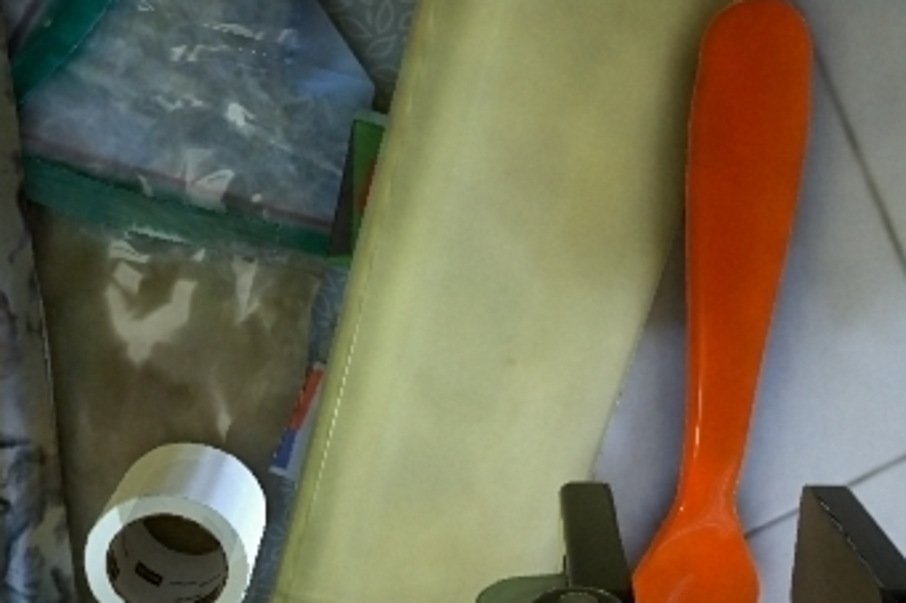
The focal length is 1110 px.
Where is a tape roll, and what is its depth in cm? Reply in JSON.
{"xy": [152, 593], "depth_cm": 41.8}
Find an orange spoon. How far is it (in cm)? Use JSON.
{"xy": [745, 123], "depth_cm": 20.6}
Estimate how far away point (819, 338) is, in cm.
23.2
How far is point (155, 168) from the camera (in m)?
0.396
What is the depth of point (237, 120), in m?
0.392
